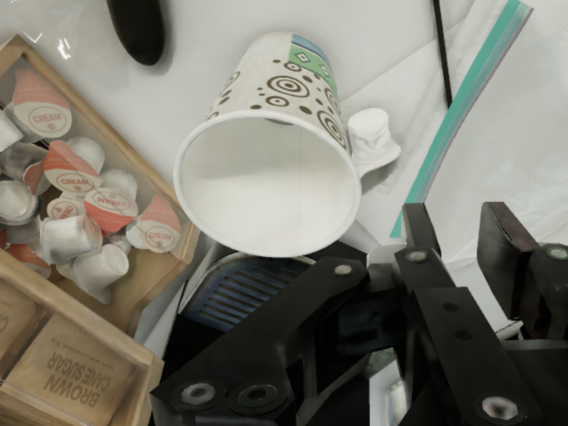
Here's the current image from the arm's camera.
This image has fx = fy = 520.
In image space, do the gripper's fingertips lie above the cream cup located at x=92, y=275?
Yes.
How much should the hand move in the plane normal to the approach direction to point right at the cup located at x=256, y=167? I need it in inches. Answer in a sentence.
In the tool frame, pointing the fingers straight at the cup located at x=256, y=167 calls for a shift of 3.4 inches to the left and 0.8 inches down.
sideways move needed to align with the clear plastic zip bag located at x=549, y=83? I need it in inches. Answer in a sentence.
The side-to-side move that centers the gripper on the clear plastic zip bag located at x=549, y=83 is 3.2 inches to the right.
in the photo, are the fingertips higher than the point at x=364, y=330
Yes.
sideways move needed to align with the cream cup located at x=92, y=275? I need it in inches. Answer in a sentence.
The side-to-side move that centers the gripper on the cream cup located at x=92, y=275 is 8.4 inches to the left.
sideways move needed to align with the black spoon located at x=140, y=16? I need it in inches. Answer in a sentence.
The side-to-side move that centers the gripper on the black spoon located at x=140, y=16 is 5.7 inches to the left.
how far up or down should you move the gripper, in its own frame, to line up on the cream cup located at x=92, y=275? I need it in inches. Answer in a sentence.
In the end effector's frame, the vertical correction needed to align with the cream cup located at x=92, y=275 is 4.2 inches down.
